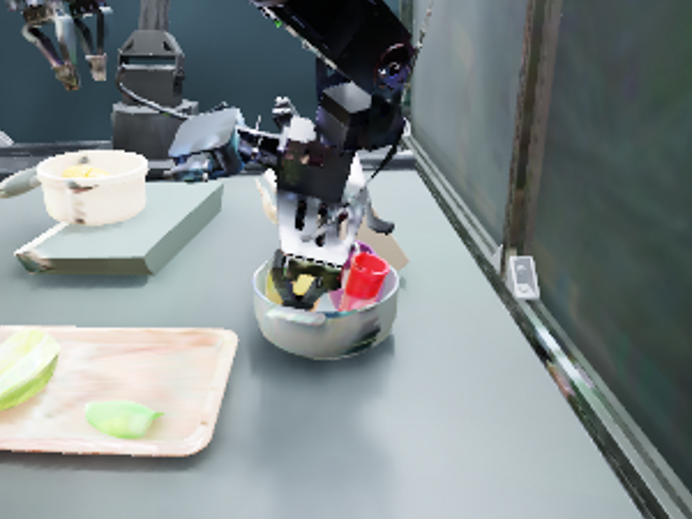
The green star fruit at [21, 360] appears at a camera distance of 42.9 cm.
The red cup at [358, 296] and the grey rectangular block at [114, 250] differ in depth, and the closer of them is the red cup.
The camera is separated from the grey bowl at [321, 337] by 47.0 cm.
